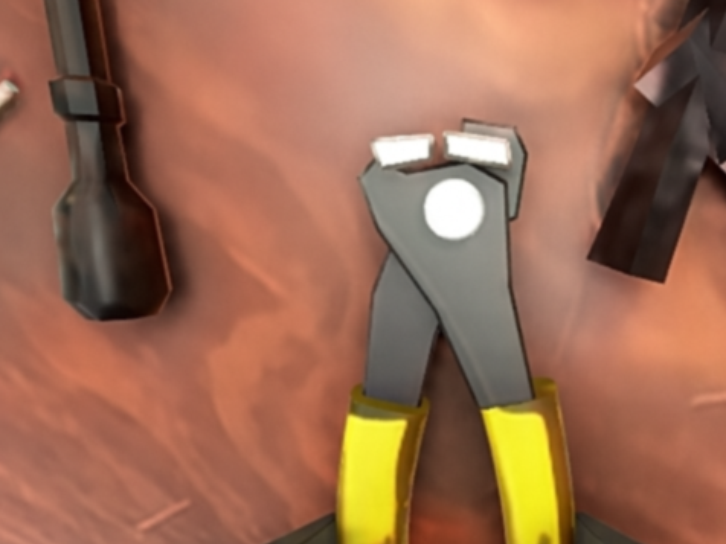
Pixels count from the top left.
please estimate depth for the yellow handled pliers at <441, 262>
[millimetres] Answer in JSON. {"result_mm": 95}
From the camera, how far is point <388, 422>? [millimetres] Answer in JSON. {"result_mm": 101}
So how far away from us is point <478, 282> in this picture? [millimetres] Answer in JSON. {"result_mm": 94}
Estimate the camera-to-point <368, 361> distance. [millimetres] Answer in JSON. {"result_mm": 104}
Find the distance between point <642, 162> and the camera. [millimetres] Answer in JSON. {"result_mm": 88}
